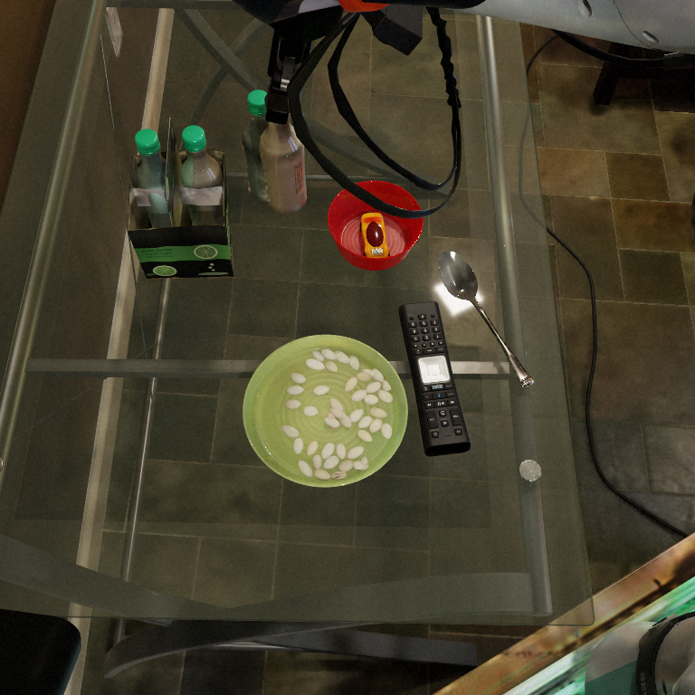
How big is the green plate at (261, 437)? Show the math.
True span ≈ 18.7 cm
Edges: (242, 410), (408, 410)
Apparent span = 408 − 242 = 166 px
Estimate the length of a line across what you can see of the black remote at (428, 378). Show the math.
True span ≈ 4.7 cm
Edges: (412, 382), (453, 374)
Apparent span = √((453 − 412)² + (382 − 374)²) = 42 px
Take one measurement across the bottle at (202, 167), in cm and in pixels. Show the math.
True span ≈ 4.6 cm
Edges: (180, 167), (220, 167)
Apparent span = 220 − 180 = 40 px
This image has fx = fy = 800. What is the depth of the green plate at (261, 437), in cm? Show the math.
Distance from the camera = focal length × true span / apparent span = 800 × 18.7 / 166 = 90.1 cm
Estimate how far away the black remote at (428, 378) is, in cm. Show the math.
Distance from the camera = focal length × true span / apparent span = 800 × 4.7 / 42 = 89.5 cm
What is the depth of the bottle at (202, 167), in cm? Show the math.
Distance from the camera = focal length × true span / apparent span = 800 × 4.6 / 40 = 92.0 cm
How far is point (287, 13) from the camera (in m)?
0.517
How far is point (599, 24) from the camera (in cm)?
37.1
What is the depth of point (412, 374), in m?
0.927
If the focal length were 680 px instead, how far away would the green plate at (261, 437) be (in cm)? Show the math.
Distance from the camera = focal length × true span / apparent span = 680 × 18.7 / 166 = 76.6 cm
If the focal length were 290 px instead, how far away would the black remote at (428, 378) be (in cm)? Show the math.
Distance from the camera = focal length × true span / apparent span = 290 × 4.7 / 42 = 32.5 cm
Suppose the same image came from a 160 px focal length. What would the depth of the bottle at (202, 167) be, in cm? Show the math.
Distance from the camera = focal length × true span / apparent span = 160 × 4.6 / 40 = 18.4 cm
